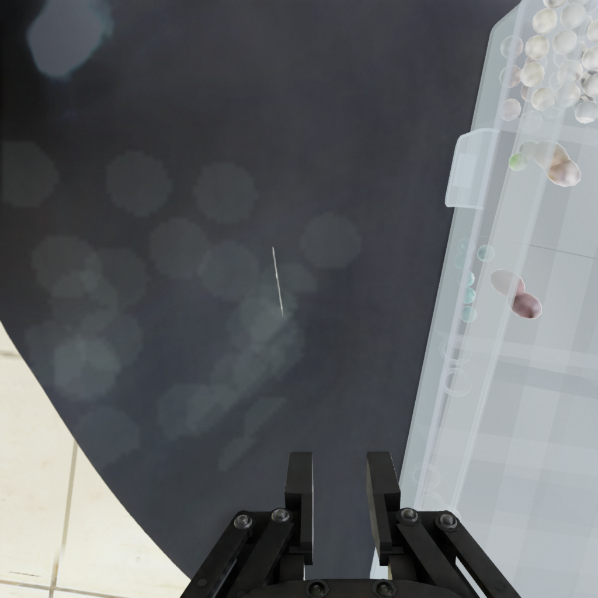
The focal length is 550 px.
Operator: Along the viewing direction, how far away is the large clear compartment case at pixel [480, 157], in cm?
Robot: roughly 22.4 centimeters
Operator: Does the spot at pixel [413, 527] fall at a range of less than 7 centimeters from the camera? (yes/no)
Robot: no
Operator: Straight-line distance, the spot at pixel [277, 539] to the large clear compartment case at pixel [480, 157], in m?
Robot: roughly 0.165 meters
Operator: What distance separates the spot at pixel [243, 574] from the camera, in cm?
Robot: roughly 13.3 centimeters
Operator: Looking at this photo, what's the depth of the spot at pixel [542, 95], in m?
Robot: roughly 0.202 meters
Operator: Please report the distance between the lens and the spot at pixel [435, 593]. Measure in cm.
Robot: roughly 12.2 centimeters
